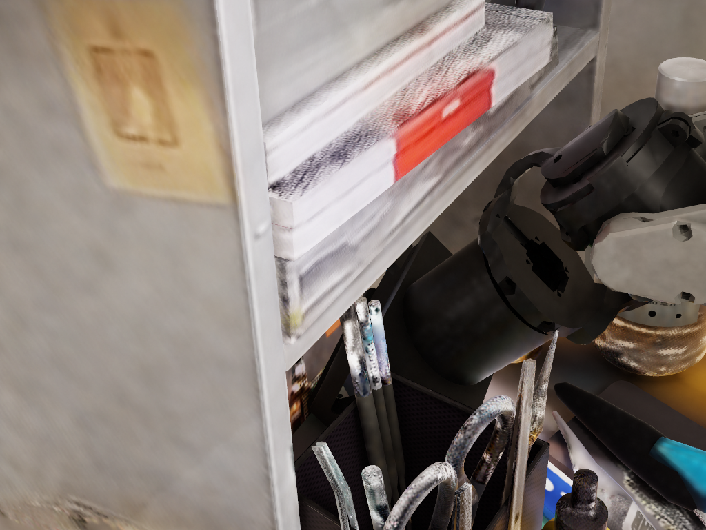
The estimated depth of the white box seen at (394,170) from the camera is 36.5 cm.
The estimated depth of the mottled silver rod seen at (371,483) from the camera is 34.5 cm.
The estimated depth of the spot at (349,281) from the camera is 37.1 cm.
The estimated depth of the spot at (316,462) from the camera is 42.0 cm.
The estimated depth of the spot at (520,322) from the camera is 44.8 cm.
The estimated depth of the spot at (493,369) from the camera is 47.9 cm.
In this image, the depth of the spot at (325,34) is roughly 33.7 cm.
The mottled silver rod seen at (371,483) and the white box seen at (394,170) are 10.8 cm apart.
